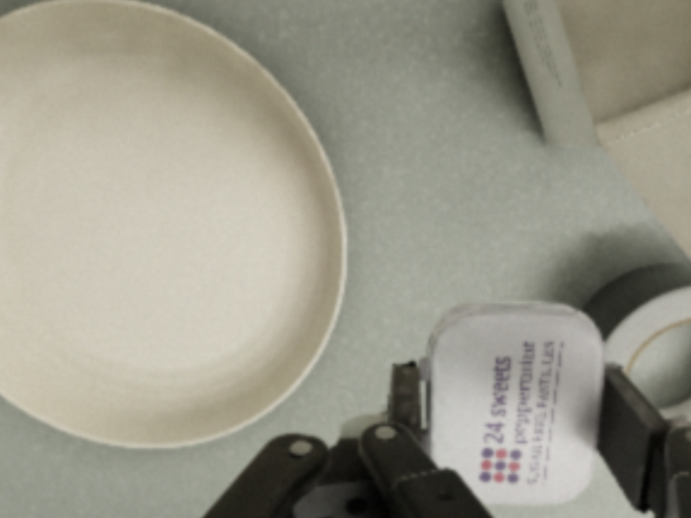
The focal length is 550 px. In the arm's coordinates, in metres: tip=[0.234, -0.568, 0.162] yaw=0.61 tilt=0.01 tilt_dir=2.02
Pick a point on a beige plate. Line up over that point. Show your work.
Beige plate: pixel (37, 220)
Going straight down, the gripper lands at: (457, 266)
Gap right in the image ≈ -0.252 m
Gap up in the image ≈ 0.029 m
Image right, in the arm's axes = (cos(yaw), sin(yaw)) = (cos(0.61), sin(0.61)) = (0.820, 0.573)
Image up, in the arm's axes = (-sin(yaw), cos(yaw)) = (-0.573, 0.820)
Move = gap right · image right + gap up · image up = -0.252 · (0.820, 0.573) + 0.029 · (-0.573, 0.820) = (-0.223, -0.121) m
Target = tip + move = (0.234, -0.568) + (-0.223, -0.121) = (0.011, -0.689) m
Length of the move = √((-0.223)² + (-0.121)²) = 0.254 m
Lined up before the move (within 0.02 m)? 0.254 ≥ 0.02, so no
